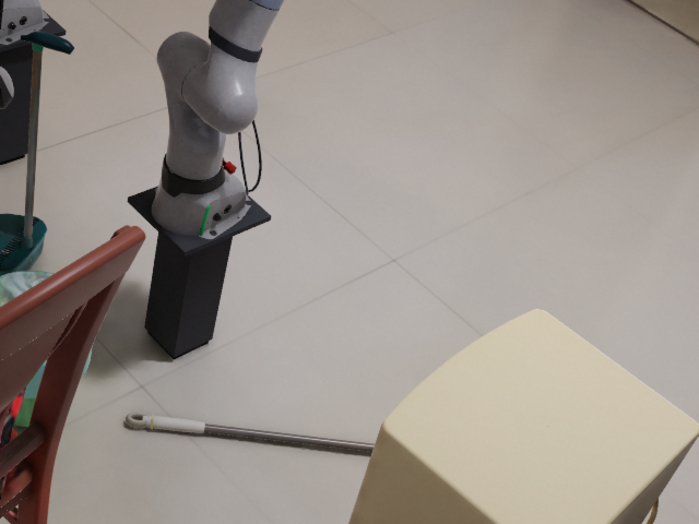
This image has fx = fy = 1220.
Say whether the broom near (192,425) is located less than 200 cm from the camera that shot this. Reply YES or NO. NO
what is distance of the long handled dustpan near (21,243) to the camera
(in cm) 279 cm
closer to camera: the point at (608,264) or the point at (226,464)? the point at (226,464)
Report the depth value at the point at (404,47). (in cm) 396 cm
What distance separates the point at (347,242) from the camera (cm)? 318 cm
